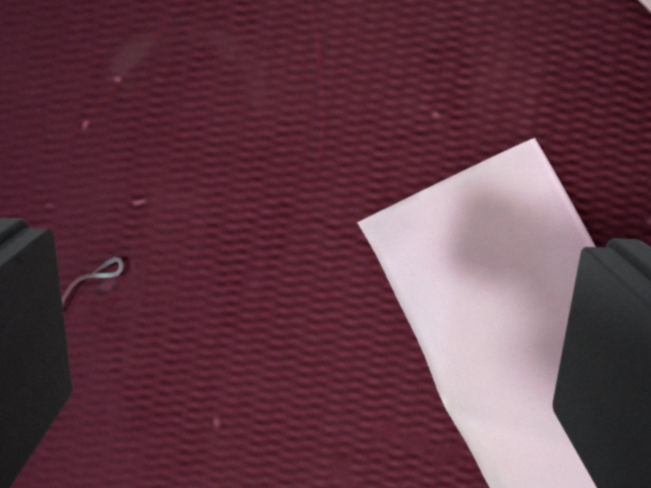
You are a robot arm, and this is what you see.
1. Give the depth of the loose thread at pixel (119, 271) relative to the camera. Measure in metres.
0.188
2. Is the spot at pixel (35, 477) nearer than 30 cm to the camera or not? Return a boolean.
true
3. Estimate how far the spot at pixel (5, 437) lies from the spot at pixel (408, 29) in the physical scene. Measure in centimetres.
16.2
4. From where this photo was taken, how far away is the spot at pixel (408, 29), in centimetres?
19.0
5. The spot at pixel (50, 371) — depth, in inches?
2.9
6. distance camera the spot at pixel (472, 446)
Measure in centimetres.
18.1
